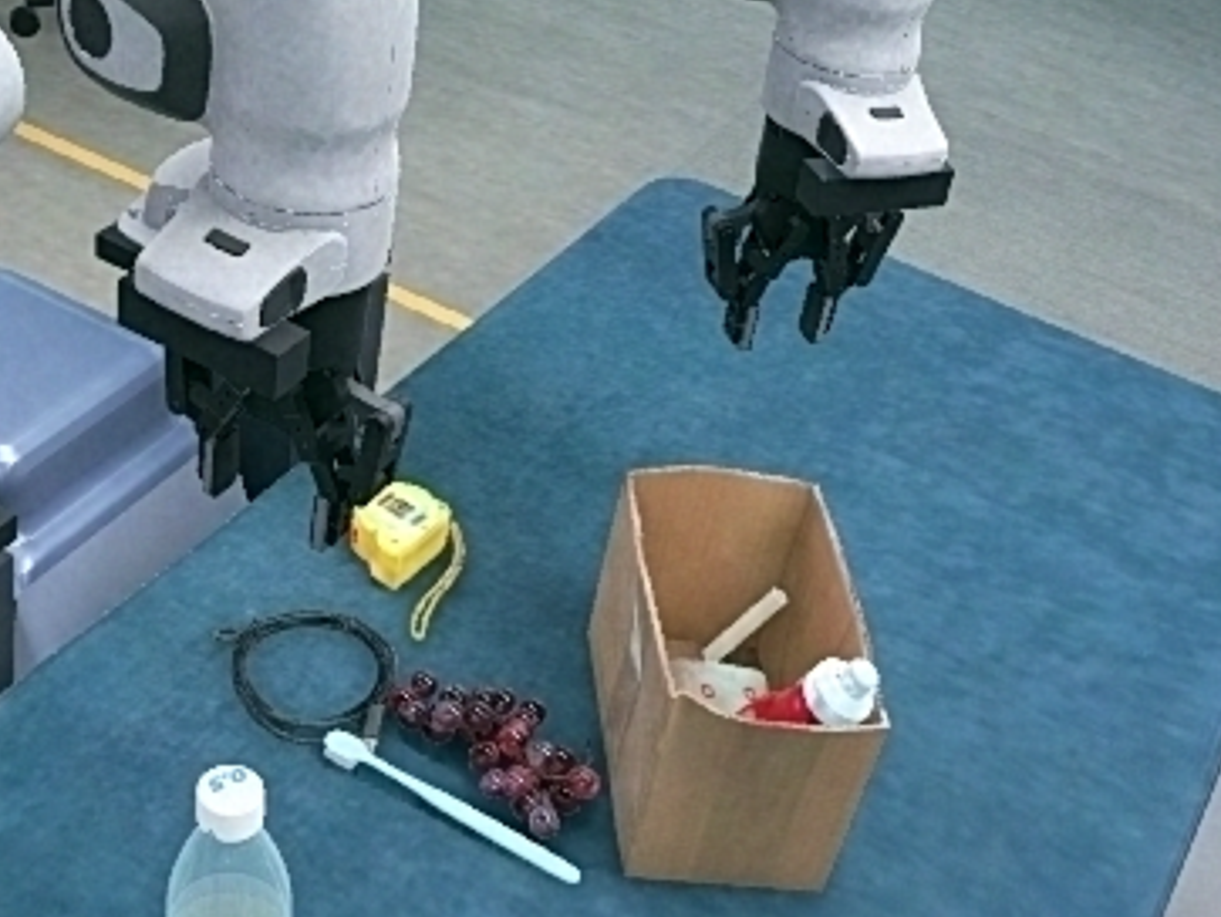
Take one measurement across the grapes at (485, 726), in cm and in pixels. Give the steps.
Physical size ≈ 14.4 cm
Edges: (416, 671), (579, 801)
Size in the image = √((579 - 416)² + (801 - 671)²) = 208 px
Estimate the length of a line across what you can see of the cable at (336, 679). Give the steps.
Physical size ≈ 11.0 cm
Edges: (232, 670), (394, 685)
Size in the image = √((394 - 232)² + (685 - 670)²) = 163 px
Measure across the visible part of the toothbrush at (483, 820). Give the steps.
Physical size ≈ 18.7 cm
Edges: (324, 738), (579, 870)
Size in the image = √((579 - 324)² + (870 - 738)²) = 287 px
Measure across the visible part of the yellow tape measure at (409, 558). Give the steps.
Physical size ≈ 7.4 cm
Edges: (378, 579), (457, 526)
Size in the image = √((457 - 378)² + (579 - 526)²) = 95 px
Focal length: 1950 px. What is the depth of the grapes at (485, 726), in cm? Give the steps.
Distance = focal length · physical size / size in the image = 1950 · 14.4 / 208 = 135.0 cm
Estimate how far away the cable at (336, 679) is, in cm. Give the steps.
Distance = focal length · physical size / size in the image = 1950 · 11.0 / 163 = 131.6 cm
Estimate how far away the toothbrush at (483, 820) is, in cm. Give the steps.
Distance = focal length · physical size / size in the image = 1950 · 18.7 / 287 = 127.1 cm
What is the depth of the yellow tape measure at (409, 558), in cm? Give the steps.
Distance = focal length · physical size / size in the image = 1950 · 7.4 / 95 = 151.9 cm
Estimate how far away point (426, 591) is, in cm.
143.1
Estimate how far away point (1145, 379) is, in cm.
182.7
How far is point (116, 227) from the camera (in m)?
1.73
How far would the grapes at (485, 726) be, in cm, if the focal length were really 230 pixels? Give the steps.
Distance = focal length · physical size / size in the image = 230 · 14.4 / 208 = 15.9 cm
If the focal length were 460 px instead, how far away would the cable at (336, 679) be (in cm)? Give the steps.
Distance = focal length · physical size / size in the image = 460 · 11.0 / 163 = 31.0 cm
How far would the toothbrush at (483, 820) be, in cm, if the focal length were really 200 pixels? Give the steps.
Distance = focal length · physical size / size in the image = 200 · 18.7 / 287 = 13.0 cm
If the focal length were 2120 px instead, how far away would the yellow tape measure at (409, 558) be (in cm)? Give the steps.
Distance = focal length · physical size / size in the image = 2120 · 7.4 / 95 = 165.1 cm
